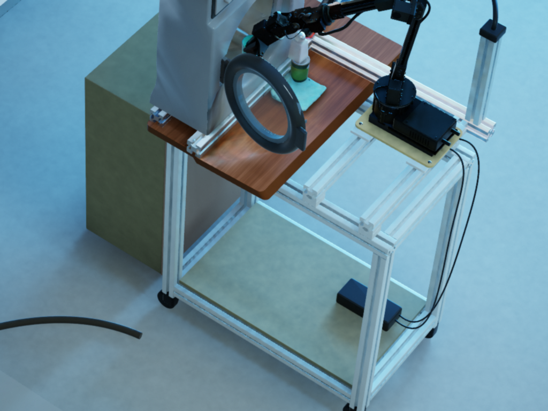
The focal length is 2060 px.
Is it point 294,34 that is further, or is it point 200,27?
point 294,34

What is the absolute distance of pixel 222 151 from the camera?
4.784 meters

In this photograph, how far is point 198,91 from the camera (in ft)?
15.311

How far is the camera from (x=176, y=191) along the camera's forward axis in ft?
16.457

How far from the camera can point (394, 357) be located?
5.210 meters

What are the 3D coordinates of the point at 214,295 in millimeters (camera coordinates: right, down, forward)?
(-152, 231, 5273)

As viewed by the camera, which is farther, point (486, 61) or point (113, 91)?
point (113, 91)

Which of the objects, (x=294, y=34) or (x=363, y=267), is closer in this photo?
(x=294, y=34)

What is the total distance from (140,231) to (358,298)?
2.010 feet

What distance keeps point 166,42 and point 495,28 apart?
0.740 meters

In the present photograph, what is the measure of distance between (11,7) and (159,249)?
1097 millimetres

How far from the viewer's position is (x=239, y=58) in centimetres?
454.7

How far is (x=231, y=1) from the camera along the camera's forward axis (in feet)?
14.896

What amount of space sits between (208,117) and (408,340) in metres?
0.912

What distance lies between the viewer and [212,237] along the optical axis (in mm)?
5428

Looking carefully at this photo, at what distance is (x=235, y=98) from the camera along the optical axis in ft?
15.267

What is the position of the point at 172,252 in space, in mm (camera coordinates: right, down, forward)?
(-258, 118, 5200)
